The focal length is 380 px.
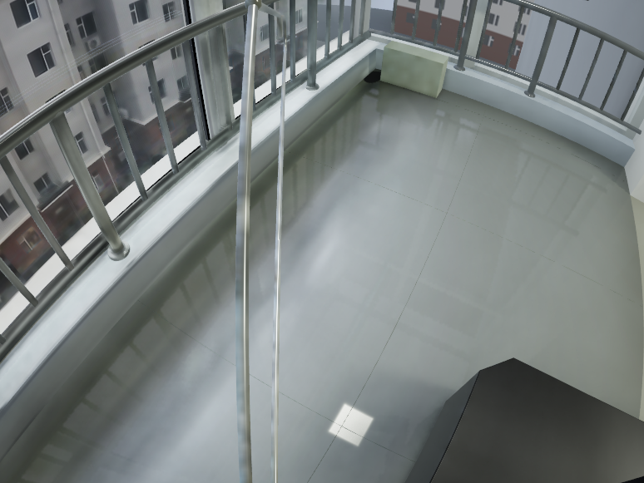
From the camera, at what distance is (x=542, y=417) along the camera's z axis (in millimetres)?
606

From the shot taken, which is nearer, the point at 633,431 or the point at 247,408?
the point at 247,408

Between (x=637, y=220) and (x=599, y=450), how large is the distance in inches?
50.39

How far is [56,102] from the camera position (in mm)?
596

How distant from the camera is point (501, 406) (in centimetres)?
62.6

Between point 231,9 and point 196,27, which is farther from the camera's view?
point 231,9

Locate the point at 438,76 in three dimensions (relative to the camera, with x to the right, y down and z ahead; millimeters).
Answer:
(592, -816, 1730)

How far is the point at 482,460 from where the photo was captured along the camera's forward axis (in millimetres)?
561

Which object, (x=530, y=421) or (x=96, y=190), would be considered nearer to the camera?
(x=530, y=421)

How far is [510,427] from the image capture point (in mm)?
598

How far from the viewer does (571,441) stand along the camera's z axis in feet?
1.866

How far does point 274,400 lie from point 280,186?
0.110 meters

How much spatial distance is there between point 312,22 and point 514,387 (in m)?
1.383

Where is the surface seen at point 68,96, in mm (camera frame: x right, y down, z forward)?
(-507, -296, 614)

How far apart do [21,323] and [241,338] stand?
96.3cm

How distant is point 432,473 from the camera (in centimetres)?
56.2

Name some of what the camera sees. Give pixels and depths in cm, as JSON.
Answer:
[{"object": "pale green box", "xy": [411, 66], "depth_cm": 176.5}, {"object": "silvery wire hanger", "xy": [245, 174], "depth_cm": 7.7}, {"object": "metal balcony railing", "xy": [153, 49], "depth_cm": 75.8}]

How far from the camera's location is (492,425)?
0.603 metres
